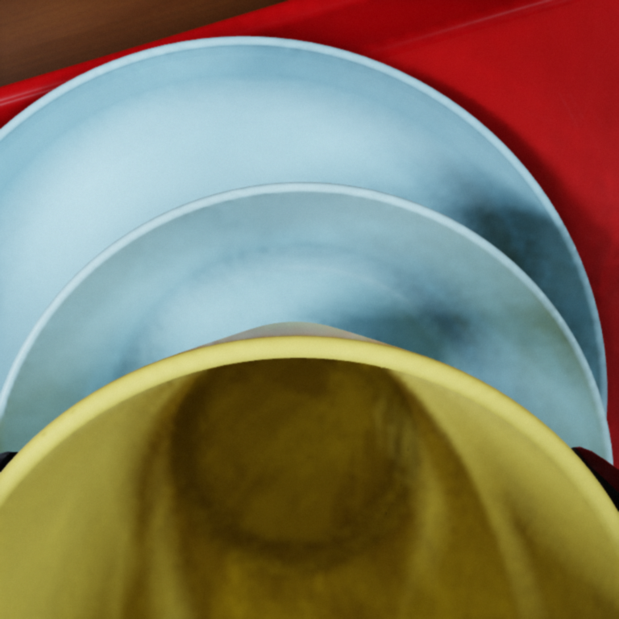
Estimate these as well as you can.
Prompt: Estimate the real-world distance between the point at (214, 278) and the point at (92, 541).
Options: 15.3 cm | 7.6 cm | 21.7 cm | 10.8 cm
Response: 7.6 cm

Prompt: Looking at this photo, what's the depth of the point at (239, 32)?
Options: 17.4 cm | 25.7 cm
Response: 17.4 cm

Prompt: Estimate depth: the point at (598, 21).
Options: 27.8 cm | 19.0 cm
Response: 19.0 cm

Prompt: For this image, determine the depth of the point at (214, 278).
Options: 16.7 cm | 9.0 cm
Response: 16.7 cm

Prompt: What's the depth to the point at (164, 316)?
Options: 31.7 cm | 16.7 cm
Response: 16.7 cm

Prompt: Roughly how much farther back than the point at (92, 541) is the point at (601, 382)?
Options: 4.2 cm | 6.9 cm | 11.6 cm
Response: 6.9 cm

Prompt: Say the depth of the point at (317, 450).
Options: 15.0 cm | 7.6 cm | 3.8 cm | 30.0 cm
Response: 15.0 cm

